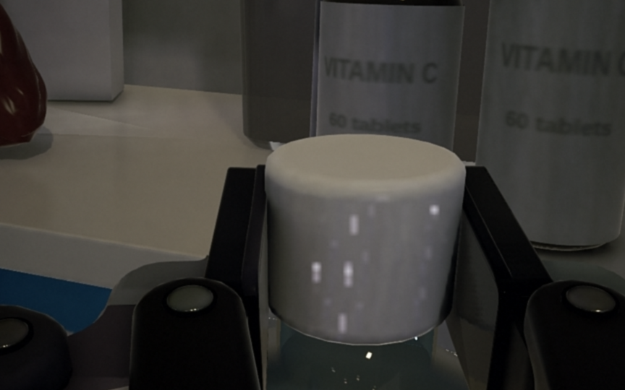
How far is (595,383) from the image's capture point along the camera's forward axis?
0.219 feet

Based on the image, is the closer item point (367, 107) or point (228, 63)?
point (367, 107)

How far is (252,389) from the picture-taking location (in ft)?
0.21

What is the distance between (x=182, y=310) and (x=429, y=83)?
0.515 ft

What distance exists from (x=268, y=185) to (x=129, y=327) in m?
0.03

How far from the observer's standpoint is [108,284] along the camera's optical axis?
0.711 ft

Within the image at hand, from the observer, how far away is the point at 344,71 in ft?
0.72

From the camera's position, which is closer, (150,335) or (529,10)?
(150,335)

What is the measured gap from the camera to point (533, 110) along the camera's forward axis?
0.21 meters

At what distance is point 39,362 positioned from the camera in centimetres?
6.8

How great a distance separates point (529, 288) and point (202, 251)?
134 mm

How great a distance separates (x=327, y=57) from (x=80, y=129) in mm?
181

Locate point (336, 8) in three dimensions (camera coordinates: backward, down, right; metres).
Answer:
(-0.216, -0.056, 0.007)

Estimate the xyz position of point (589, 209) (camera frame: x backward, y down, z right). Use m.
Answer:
(-0.214, 0.004, 0.081)

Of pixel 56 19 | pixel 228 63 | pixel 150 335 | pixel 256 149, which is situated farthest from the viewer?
pixel 228 63

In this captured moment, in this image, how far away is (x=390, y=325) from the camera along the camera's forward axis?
10.1 cm

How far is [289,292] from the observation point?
0.10 metres

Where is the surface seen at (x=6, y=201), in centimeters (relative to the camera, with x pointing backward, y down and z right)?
(-24.3, 0.2, -10.5)

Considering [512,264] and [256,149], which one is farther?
[256,149]

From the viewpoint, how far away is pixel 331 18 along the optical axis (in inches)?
8.62

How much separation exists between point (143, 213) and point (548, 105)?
131mm

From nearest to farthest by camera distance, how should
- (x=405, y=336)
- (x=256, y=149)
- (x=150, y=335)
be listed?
(x=150, y=335) < (x=405, y=336) < (x=256, y=149)
